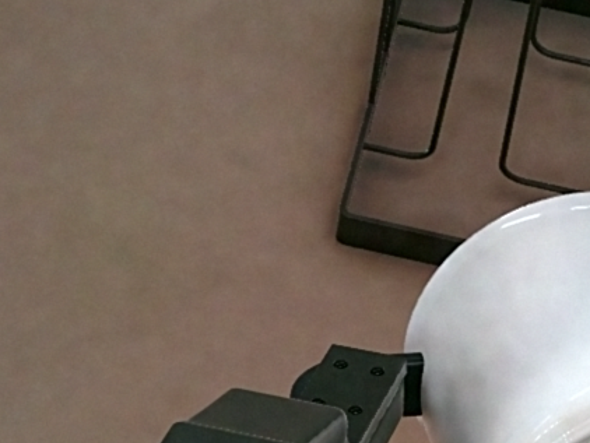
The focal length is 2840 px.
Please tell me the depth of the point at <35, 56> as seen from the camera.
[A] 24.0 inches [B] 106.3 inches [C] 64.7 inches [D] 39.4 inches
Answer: [D] 39.4 inches
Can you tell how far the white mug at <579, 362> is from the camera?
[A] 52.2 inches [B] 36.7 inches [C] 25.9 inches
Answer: [C] 25.9 inches
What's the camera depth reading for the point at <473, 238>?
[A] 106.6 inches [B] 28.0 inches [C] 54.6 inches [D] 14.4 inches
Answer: [B] 28.0 inches
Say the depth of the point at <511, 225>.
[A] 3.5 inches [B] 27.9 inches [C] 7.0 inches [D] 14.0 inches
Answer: [B] 27.9 inches
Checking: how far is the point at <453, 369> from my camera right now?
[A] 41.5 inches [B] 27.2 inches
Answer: [B] 27.2 inches
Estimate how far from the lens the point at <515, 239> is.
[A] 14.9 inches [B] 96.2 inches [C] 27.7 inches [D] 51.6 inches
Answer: [C] 27.7 inches
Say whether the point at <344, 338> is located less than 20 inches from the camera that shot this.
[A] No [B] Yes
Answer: [A] No
